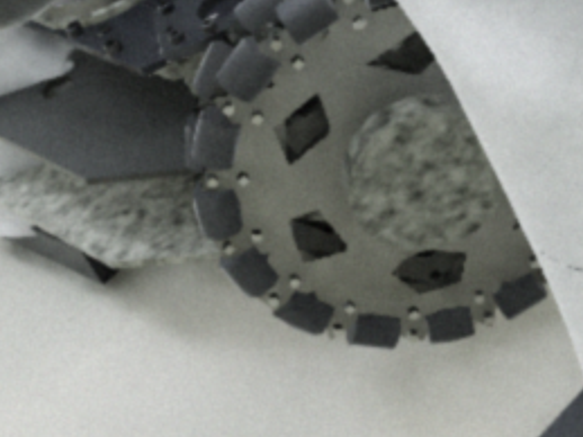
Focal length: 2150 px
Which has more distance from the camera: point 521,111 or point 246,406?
Point 246,406.
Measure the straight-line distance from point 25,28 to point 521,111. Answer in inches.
18.6 in.
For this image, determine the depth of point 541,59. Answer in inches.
26.2 in.
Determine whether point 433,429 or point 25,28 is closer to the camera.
Point 433,429.
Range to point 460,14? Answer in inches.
26.8 in.
